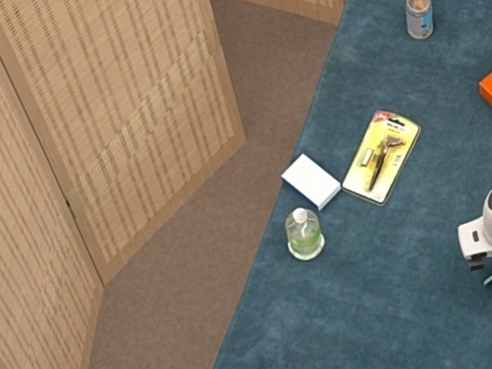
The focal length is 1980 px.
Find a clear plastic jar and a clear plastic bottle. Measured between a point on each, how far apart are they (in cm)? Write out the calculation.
Clear plastic jar: pixel (419, 30), depth ≈ 407.6 cm
Clear plastic bottle: pixel (310, 240), depth ≈ 384.1 cm
Gap in the image plane ≈ 47.7 cm
Depth gap = 407.6 − 384.1 = 23.5 cm
Distance = √(gap in the image plane² + depth gap²) = √(47.7² + 23.5²) = 53.2 cm
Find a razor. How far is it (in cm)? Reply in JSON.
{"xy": [377, 173], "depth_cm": 396.9}
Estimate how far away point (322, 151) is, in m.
4.019
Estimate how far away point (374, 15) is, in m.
4.144
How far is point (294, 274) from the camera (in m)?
3.908
